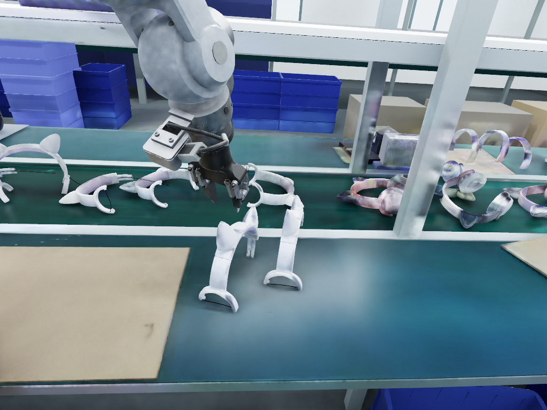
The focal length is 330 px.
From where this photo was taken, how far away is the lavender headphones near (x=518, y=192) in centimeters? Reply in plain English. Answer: The photo places the lavender headphones near (x=518, y=192) at a depth of 100.8 centimeters.
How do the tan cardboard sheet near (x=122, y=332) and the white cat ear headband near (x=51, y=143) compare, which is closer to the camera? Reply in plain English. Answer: Weighing the tan cardboard sheet near (x=122, y=332) against the white cat ear headband near (x=51, y=143) for camera distance, the nearer is the tan cardboard sheet.
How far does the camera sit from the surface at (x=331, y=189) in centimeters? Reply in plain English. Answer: The surface at (x=331, y=189) sits 100.8 centimeters from the camera.
